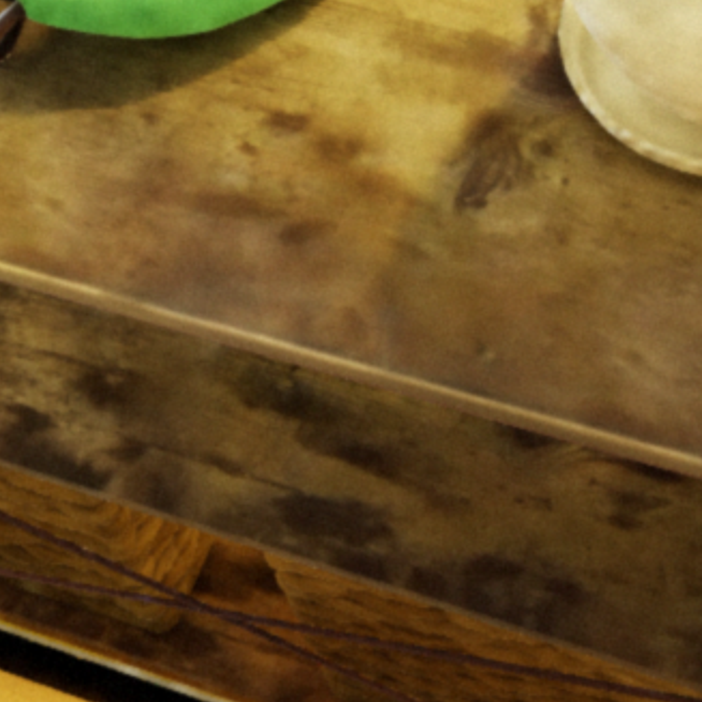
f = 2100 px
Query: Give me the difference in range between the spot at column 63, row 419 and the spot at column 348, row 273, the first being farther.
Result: The spot at column 63, row 419 is 340 mm farther back.
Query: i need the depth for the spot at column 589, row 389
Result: About 937 mm.
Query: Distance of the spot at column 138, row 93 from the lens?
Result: 1054 mm or so.
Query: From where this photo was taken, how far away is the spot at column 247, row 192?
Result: Estimated at 1015 mm.
